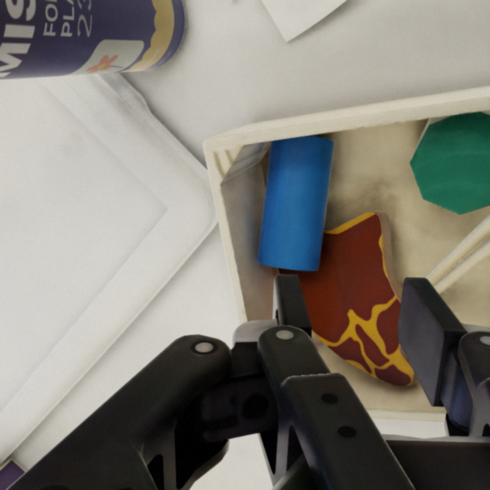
So is the chopstick at (463, 245) left of the fingers, or right of them?
Answer: Right.
I'm trying to aim at the blue cylindrical block at (302, 218) — tell me the sideways and up/down shift. [cm]
Answer: Left by 0.7 cm and up by 0.2 cm.
How far is pixel (237, 267) in front of your fingers, counting only the gripper's forward direction (cm)?
Answer: Approximately 6.9 cm.
How far is pixel (388, 101) beyond where the jaws currently end, along the gripper axis (cm)?
Answer: Approximately 11.1 cm.
